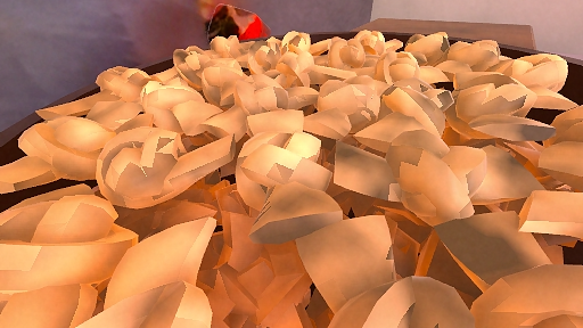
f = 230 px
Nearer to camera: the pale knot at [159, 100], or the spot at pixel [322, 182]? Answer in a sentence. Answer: Comparing the pale knot at [159, 100] with the spot at pixel [322, 182], the nearer to the camera is the spot at pixel [322, 182].
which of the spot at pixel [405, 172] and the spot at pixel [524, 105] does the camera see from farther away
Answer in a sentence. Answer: For the spot at pixel [405, 172] versus the spot at pixel [524, 105], the deeper object is the spot at pixel [524, 105].
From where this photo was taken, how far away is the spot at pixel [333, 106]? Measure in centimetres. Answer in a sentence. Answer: The camera is separated from the spot at pixel [333, 106] by 10 centimeters.
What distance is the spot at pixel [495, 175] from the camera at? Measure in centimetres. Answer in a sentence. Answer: Along the camera's viewing axis, the spot at pixel [495, 175] is 6 centimeters out.
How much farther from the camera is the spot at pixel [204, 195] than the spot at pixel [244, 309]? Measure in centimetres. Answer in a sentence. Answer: The range offset of the spot at pixel [204, 195] beyond the spot at pixel [244, 309] is 3 centimeters.
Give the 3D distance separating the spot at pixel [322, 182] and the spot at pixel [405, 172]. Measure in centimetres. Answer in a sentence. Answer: Between the spot at pixel [322, 182] and the spot at pixel [405, 172], the distance is 2 centimeters.
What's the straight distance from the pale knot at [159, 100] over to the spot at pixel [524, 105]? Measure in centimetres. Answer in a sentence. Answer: The segment joining the pale knot at [159, 100] and the spot at pixel [524, 105] has a length of 15 centimeters.
